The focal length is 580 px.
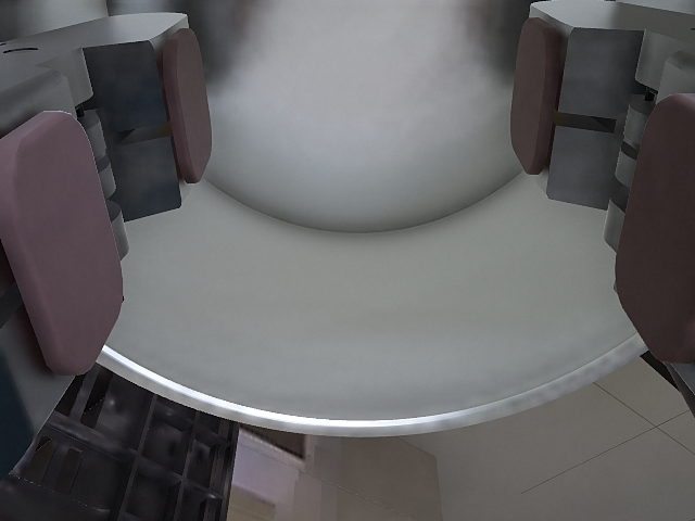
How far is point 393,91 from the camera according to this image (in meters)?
0.169

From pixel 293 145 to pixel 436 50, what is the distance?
0.166ft

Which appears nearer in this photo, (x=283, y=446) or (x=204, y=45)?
(x=204, y=45)

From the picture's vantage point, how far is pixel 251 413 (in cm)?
14.4

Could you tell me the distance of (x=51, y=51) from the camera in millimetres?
88

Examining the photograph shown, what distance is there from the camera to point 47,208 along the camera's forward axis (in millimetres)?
63

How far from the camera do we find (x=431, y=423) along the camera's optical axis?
145 millimetres

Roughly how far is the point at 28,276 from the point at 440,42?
0.131 m

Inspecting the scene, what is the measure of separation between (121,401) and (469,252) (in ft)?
0.708

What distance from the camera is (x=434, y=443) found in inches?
69.00

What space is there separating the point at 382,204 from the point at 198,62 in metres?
0.081

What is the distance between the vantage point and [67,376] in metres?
0.070

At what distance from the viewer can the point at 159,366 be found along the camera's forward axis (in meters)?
0.138

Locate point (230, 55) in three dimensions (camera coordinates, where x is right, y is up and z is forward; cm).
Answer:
(-3.3, 5.7, 16.3)

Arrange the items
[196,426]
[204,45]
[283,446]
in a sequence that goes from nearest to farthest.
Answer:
[204,45] → [196,426] → [283,446]

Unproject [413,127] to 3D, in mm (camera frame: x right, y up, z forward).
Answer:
(20, 40, 176)

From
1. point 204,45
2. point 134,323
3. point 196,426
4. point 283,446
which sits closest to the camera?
point 134,323

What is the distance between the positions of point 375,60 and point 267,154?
1.75 inches

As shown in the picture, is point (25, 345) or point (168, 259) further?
point (168, 259)

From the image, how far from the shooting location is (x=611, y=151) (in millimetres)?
108

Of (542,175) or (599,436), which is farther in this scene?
(599,436)

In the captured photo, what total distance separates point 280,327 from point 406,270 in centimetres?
4.5

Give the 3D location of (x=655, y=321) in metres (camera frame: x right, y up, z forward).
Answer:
(0.038, -0.007, 0.071)
